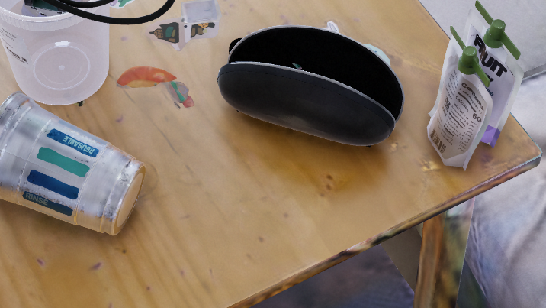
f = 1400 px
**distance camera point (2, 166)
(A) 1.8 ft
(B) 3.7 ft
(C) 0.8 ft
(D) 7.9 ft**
B

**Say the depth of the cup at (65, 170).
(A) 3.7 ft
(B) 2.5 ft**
A

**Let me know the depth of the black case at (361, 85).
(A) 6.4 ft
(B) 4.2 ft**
B

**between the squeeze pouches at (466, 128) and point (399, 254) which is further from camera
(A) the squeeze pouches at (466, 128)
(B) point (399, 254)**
B

